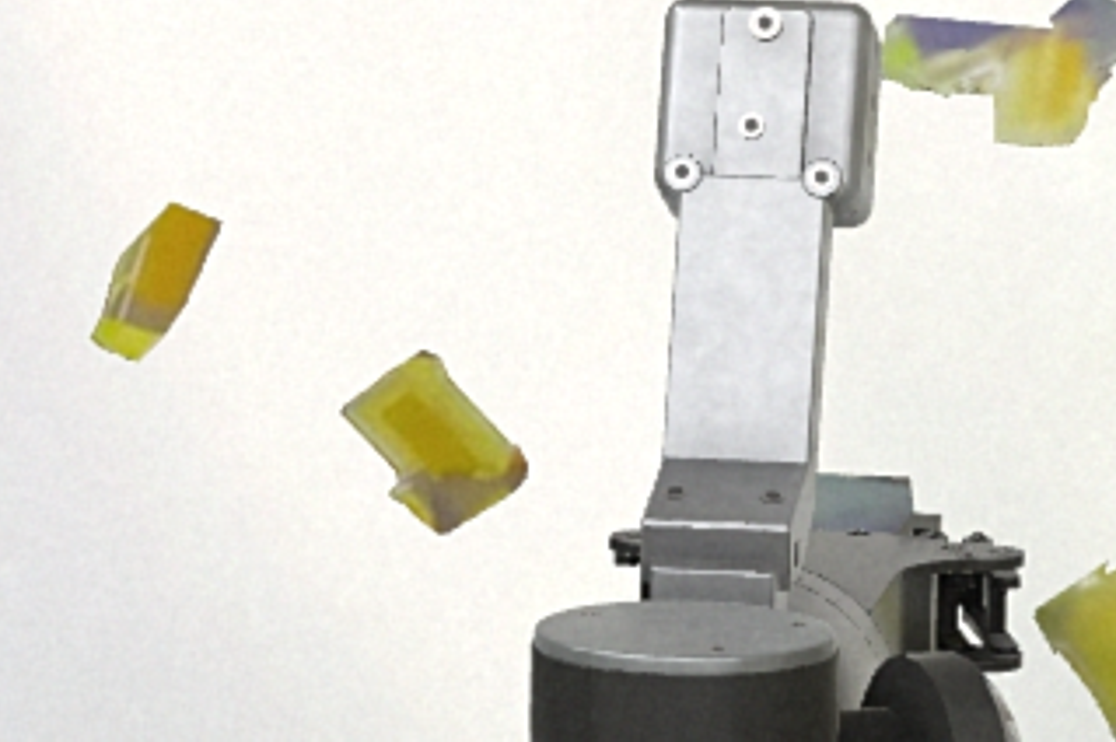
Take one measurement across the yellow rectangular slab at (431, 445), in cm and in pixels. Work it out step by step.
Physical span ≈ 2.5 cm
Edges: (395, 478), (477, 406)
Span in pixels = √((477 − 395)² + (478 − 406)²) = 109 px
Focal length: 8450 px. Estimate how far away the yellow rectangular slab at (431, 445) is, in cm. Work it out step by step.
Distance from the camera = focal length × physical span ÷ span in pixels = 8450 × 2.5 ÷ 109 = 193.8 cm
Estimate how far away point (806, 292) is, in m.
1.710
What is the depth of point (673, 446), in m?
1.706
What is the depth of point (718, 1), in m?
1.735
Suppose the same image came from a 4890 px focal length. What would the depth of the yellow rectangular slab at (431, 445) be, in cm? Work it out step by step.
Distance from the camera = focal length × physical span ÷ span in pixels = 4890 × 2.5 ÷ 109 = 112.2 cm
